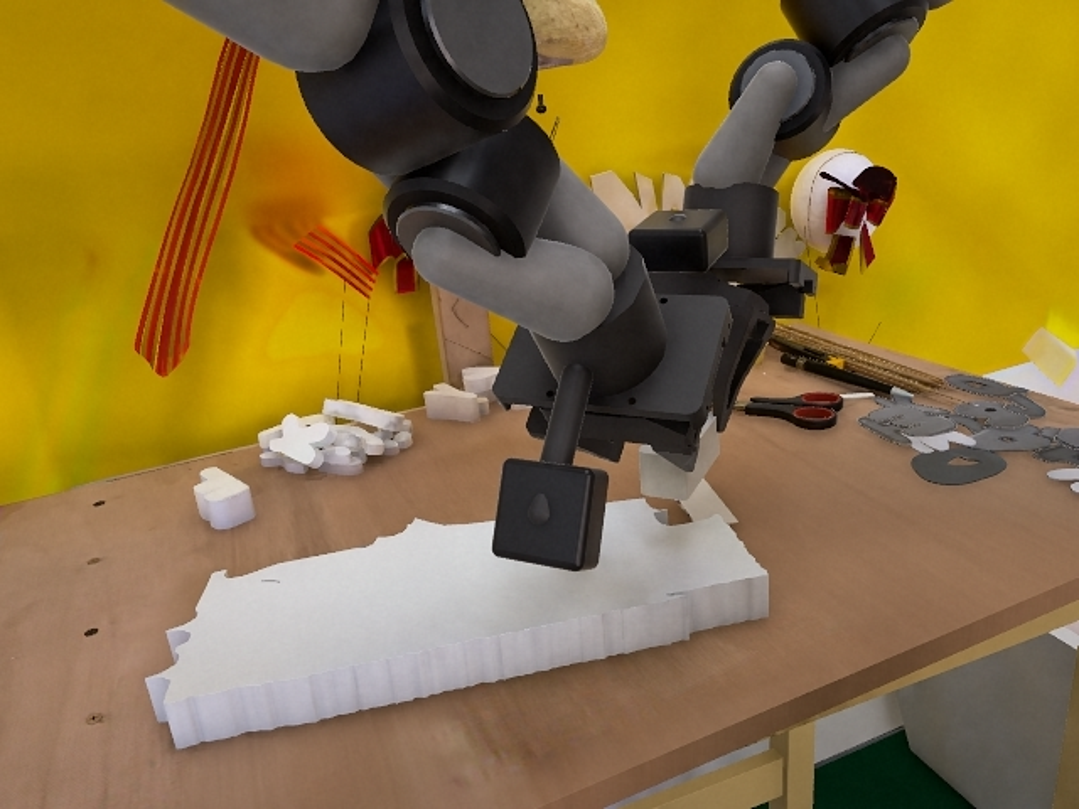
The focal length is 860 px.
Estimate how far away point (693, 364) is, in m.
0.378
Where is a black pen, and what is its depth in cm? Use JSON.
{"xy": [793, 359], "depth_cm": 82.9}
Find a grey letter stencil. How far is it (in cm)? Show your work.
Pixel: (990, 385)
Edges: (944, 379), (1019, 394)
Span in pixels = sqrt((1019 - 944)**2 + (394 - 379)**2) = 76 px
Physical span ~ 6.3 cm
Depth = focal length * physical span / span in pixels = 860 * 6.3 / 76 = 71.3 cm
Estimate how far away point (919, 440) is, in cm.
65.5
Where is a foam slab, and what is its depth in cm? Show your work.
Pixel: (442, 634)
Edges: (173, 662), (738, 538)
Span in pixels = sqrt((738 - 173)**2 + (662 - 538)**2) = 578 px
Physical span ~ 30.9 cm
Depth = focal length * physical span / span in pixels = 860 * 30.9 / 578 = 46.0 cm
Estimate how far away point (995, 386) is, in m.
0.741
